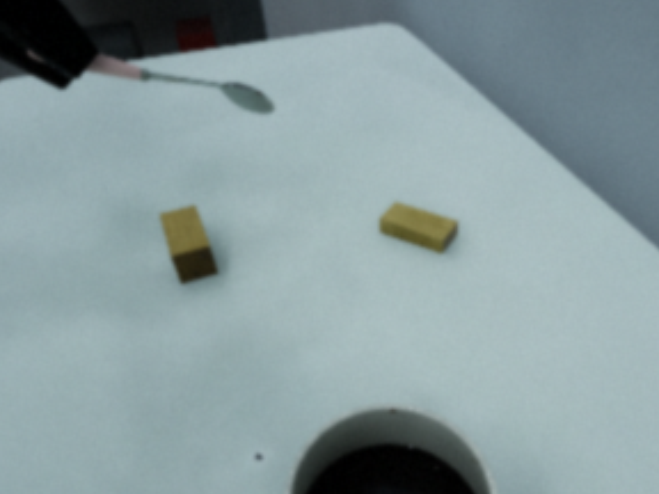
how far apart the wooden block located at <394, 220> and the spoon located at <236, 94>
(a) 9.1 cm (b) 5.5 cm (c) 14.9 cm
Answer:
c
How far back from the lens is the wooden block located at <394, 220>?
(a) 41.8 cm (b) 21.0 cm
Answer:
a
Measure pixel <616, 161> to pixel <541, 1>, straight line.
(a) 17.3 cm (b) 3.9 cm (c) 8.2 cm (d) 1.8 cm
Answer:
a
If you measured straight from pixel <641, 58> to pixel <392, 236> with a ruler, what would you get?
(a) 40.9 cm (b) 22.8 cm
Answer:
b
Of pixel <348, 485> and pixel <392, 236>, which one is farther from the camera?
(a) pixel <348, 485> (b) pixel <392, 236>
Answer:
b
depth check: pixel <541, 1> vs the spoon located at <236, 94>, which is farther
(a) pixel <541, 1> (b) the spoon located at <236, 94>
Answer:
a
Checking: how far is pixel <641, 58> from my camera right now?
(a) 26.8 cm (b) 39.2 cm (c) 83.9 cm (d) 57.4 cm
Answer:
b
